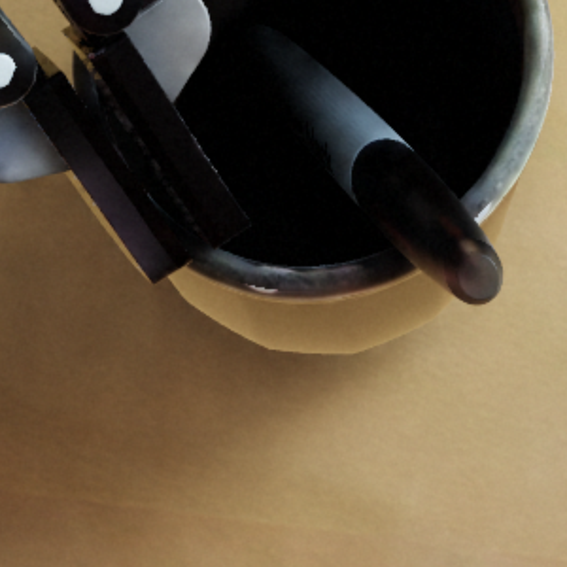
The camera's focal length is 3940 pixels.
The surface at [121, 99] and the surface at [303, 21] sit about 10.8 cm from each other.
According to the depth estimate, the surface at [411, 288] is 61.8 cm from the camera.
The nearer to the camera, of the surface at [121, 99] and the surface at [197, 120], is the surface at [121, 99].
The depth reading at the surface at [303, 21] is 68.6 cm.
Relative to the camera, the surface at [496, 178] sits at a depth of 59.7 cm.
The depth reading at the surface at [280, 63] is 65.6 cm.
